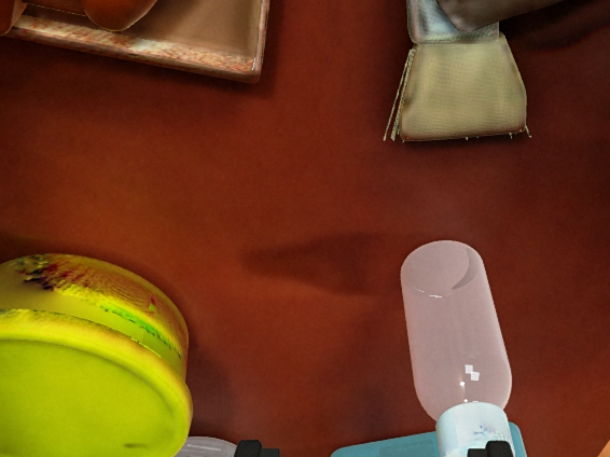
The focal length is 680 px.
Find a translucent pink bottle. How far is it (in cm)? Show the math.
Location: (440, 332)
Edge pixels: (408, 335), (497, 321)
Apparent span = sqrt((497 - 408)**2 + (335 - 321)**2) = 90 px
True span ~ 3.0 cm
Depth = focal length * true span / apparent span = 680 * 3.0 / 90 = 22.7 cm
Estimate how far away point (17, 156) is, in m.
0.215
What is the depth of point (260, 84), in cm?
20.1
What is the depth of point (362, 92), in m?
0.204
